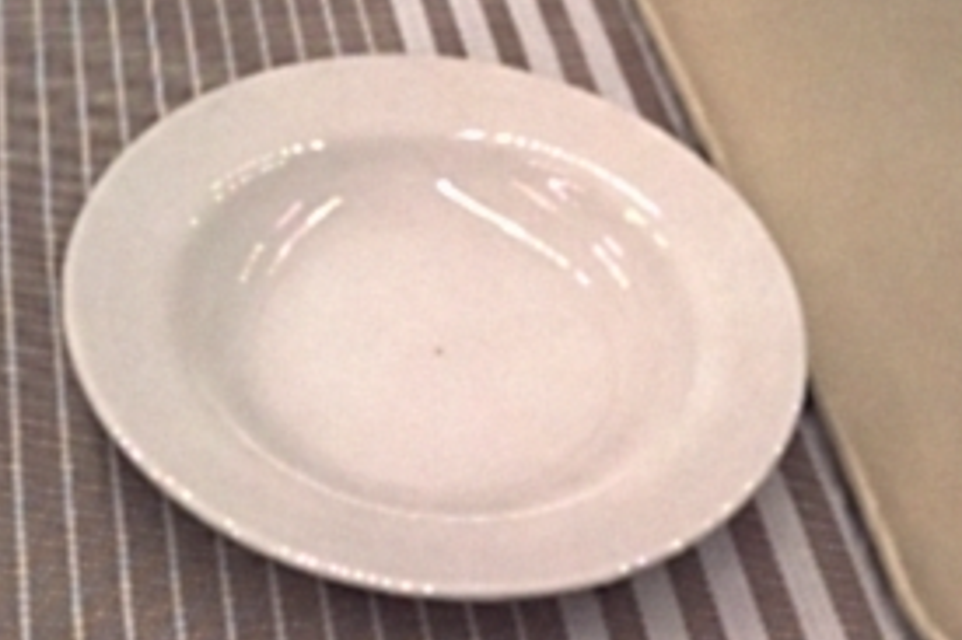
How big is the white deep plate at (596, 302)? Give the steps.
True span ≈ 20.8 cm
Opposite edges: (62, 328), (803, 328)
Span in the image = 803 - 62 = 741 px
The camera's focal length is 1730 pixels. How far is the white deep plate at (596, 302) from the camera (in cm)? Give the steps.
Depth = focal length * true span / span in the image = 1730 * 20.8 / 741 = 48.6 cm
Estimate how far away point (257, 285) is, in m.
0.516
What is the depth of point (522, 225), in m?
0.551
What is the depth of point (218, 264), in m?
0.508
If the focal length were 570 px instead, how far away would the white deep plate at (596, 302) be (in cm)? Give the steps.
Depth = focal length * true span / span in the image = 570 * 20.8 / 741 = 16.0 cm
